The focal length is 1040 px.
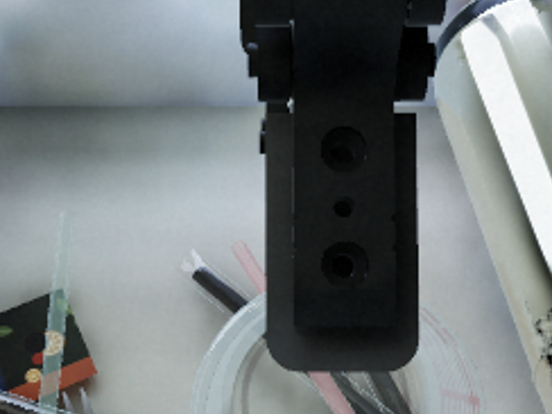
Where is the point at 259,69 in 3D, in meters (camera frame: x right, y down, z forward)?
(-0.002, -0.019, 0.146)

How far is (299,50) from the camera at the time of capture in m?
0.14

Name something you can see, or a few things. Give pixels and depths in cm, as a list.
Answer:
- silver cocktail shaker (523, 105): 34.8 cm

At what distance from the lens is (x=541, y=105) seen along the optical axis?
345mm

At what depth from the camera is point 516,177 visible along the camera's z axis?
1.110 ft

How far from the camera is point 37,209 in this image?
1.337 ft

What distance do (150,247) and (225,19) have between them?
0.10 m

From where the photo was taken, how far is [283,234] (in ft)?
0.49

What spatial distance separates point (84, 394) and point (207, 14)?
6.51 inches

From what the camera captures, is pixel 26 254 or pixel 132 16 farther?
pixel 132 16

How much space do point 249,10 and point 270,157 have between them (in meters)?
0.06

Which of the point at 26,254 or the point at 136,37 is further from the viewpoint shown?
the point at 136,37

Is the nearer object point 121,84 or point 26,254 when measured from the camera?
point 26,254

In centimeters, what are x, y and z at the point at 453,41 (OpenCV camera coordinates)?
(6.6, -6.1, 38.6)

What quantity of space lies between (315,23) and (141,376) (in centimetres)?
24.6

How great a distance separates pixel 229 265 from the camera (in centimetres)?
38.9

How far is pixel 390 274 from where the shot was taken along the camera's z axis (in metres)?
0.14

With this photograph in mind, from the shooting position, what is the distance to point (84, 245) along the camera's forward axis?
1.298ft
